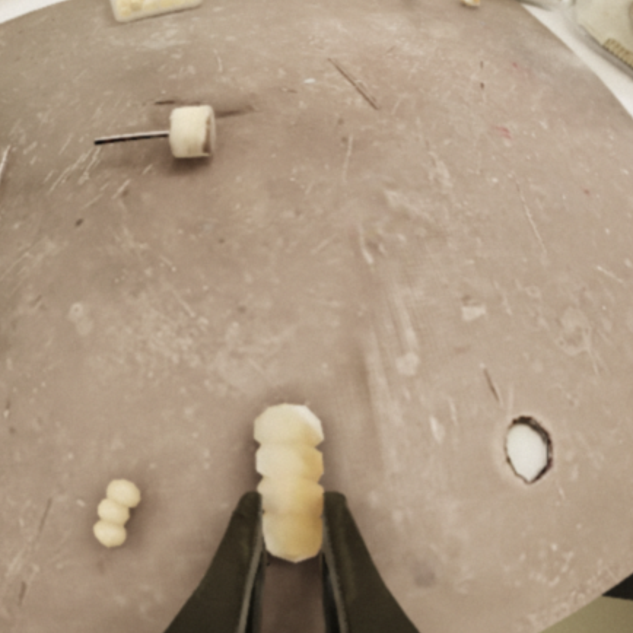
In this image, the depth of the felt polishing wheel seen at <188, 124> is roughly 138 mm.
In this image, the depth of the spot at <393, 331> is roughly 132 mm.
In this image, the depth of the rounded white machine seen at <620, 12> is roughly 233 mm.
In this image, the depth of the spot at <54, 225> is roughly 137 mm.
In this image, the depth of the spot at <146, 474> is roughly 106 mm.
